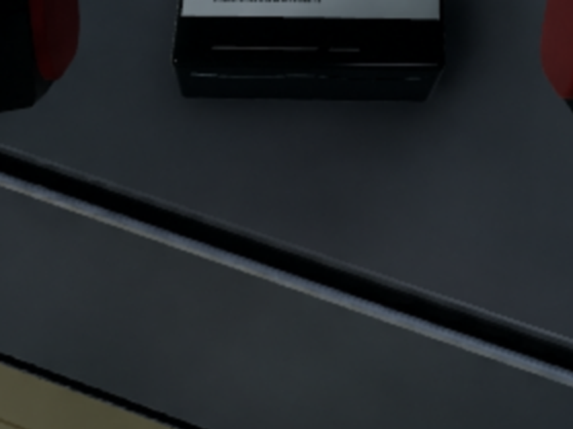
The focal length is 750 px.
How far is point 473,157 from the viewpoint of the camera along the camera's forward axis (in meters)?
0.240

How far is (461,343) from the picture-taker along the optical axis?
22.6cm

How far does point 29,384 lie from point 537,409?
527mm

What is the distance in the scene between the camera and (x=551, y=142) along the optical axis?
0.794 feet

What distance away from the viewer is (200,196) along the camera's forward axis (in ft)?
0.773

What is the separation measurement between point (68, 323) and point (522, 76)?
0.543 meters

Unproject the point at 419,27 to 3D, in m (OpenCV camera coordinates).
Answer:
(0.040, -0.056, 0.223)

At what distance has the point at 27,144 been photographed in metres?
0.240

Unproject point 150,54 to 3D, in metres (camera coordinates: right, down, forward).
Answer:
(-0.046, -0.055, 0.251)

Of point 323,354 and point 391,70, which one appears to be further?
point 323,354

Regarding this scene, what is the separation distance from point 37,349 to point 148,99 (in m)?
0.502

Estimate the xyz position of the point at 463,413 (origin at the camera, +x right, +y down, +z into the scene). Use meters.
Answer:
(0.153, 0.172, 0.670)

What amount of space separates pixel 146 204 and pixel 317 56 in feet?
0.240

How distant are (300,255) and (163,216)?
0.047m

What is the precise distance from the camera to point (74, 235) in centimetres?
71.4

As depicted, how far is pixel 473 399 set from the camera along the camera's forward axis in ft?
2.210

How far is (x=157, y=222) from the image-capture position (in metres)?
0.242

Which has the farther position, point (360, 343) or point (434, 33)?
point (360, 343)

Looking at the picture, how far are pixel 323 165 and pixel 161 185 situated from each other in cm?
5.2

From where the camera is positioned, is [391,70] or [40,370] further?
[40,370]

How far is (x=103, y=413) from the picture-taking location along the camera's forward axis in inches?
32.54
